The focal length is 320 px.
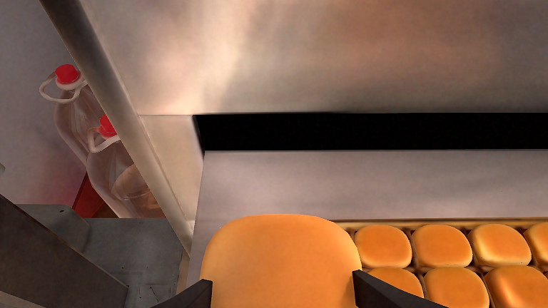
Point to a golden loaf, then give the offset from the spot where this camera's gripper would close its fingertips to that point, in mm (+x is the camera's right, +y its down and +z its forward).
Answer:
(431, 244), offset (168, 50, 231)

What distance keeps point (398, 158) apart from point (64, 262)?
591 mm

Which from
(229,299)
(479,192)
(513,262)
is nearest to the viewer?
(229,299)

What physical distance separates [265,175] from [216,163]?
0.222ft

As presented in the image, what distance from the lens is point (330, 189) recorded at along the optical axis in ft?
1.33

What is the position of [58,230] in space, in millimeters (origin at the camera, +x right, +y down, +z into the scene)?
(-533, 190, 801)

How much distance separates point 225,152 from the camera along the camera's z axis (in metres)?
0.44

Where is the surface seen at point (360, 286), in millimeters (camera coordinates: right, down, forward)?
(26, 40, 97)

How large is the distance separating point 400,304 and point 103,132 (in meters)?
0.88

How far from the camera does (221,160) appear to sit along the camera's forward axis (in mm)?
430

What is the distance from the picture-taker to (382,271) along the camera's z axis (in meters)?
0.34

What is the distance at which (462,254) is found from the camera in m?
0.34

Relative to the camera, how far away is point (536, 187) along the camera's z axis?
0.41 m

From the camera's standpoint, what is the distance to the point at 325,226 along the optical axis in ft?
0.38

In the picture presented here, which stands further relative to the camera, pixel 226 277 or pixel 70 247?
pixel 70 247

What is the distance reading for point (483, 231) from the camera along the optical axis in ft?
1.19

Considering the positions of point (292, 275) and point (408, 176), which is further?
point (408, 176)

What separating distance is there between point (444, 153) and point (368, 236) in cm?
17.9
